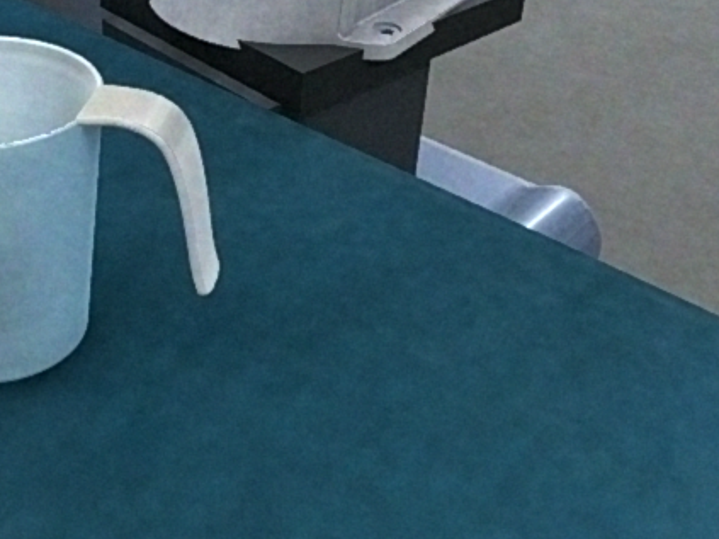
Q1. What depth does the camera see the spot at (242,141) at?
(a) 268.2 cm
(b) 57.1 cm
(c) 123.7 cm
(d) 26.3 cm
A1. b

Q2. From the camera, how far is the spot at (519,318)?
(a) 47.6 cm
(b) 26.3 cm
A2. a

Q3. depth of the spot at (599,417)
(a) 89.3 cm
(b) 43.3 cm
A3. b

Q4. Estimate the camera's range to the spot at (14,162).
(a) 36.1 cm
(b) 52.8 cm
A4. a

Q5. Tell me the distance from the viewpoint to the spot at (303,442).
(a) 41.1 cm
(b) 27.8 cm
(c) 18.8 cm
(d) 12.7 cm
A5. a

